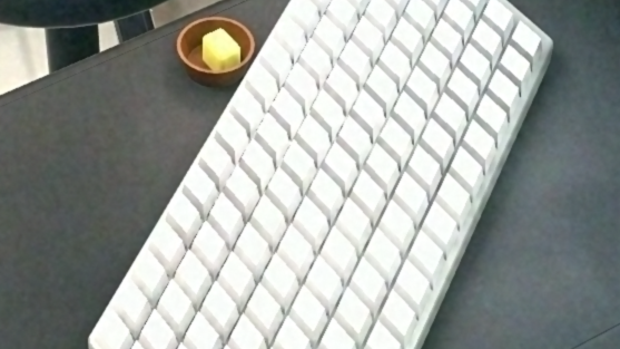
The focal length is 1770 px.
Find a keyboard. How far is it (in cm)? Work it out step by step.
Position in the image: (370, 192)
Opposite edges: (217, 123), (457, 267)
Span in the image = sqrt((457 - 217)^2 + (267 - 123)^2) = 280 px
Physical span: about 14.0 cm
Distance = focal length * physical span / span in the image = 1770 * 14.0 / 280 = 88.5 cm
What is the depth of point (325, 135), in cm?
89.4
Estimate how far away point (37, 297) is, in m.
0.870
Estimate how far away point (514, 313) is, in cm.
84.6
